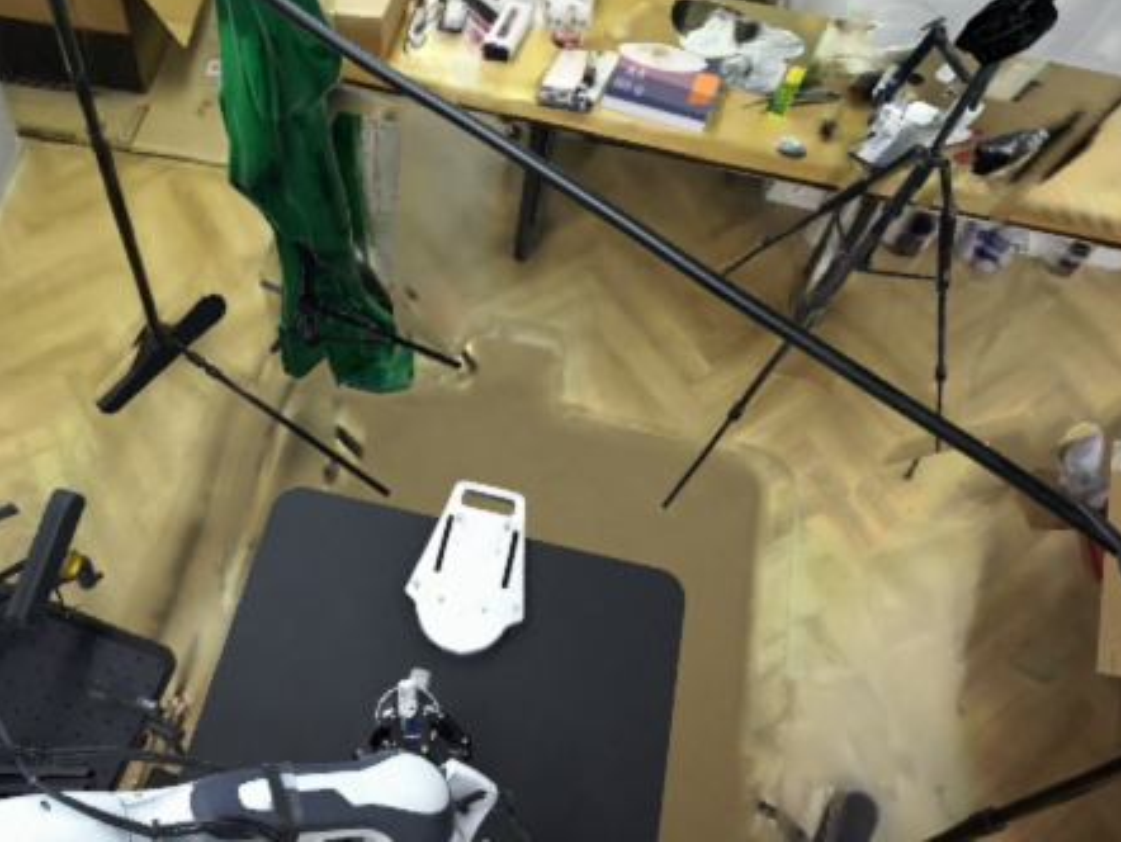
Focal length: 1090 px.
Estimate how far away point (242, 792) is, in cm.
89.2
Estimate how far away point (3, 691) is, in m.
1.508
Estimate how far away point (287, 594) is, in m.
1.706
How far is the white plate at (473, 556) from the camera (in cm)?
178.5
